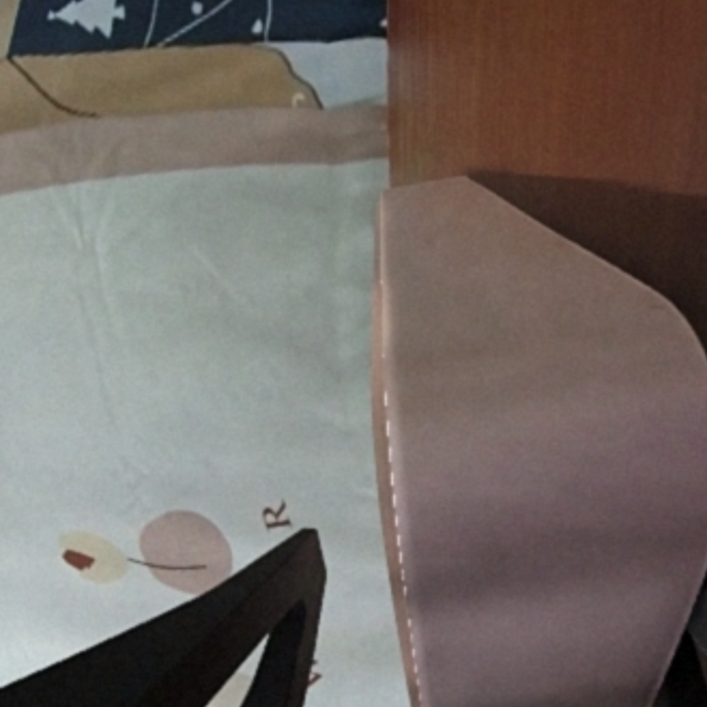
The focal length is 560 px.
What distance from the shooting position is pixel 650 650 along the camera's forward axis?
0.069 meters

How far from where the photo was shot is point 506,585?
6.6cm

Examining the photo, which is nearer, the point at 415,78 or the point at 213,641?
the point at 213,641

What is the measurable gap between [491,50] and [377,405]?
0.212m

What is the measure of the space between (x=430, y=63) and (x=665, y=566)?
0.324 meters

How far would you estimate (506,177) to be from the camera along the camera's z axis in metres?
0.228

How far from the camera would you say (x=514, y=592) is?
0.217 ft

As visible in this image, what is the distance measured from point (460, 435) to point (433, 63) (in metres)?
0.306

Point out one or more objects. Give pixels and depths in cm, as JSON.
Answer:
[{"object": "long tray", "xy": [521, 411], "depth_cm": 6.5}]

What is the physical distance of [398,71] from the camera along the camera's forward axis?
1.283 feet

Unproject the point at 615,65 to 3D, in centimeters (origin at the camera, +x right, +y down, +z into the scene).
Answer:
(7.2, -8.7, 13.6)

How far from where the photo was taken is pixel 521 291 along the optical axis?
87 millimetres

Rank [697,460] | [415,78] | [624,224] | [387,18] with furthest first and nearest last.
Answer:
[387,18] > [415,78] > [624,224] > [697,460]

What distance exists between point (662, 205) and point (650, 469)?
9.9cm

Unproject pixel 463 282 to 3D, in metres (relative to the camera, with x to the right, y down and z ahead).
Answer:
(0.020, -0.013, 0.099)

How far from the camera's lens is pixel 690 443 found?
0.058m

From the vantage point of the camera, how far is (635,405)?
61 mm
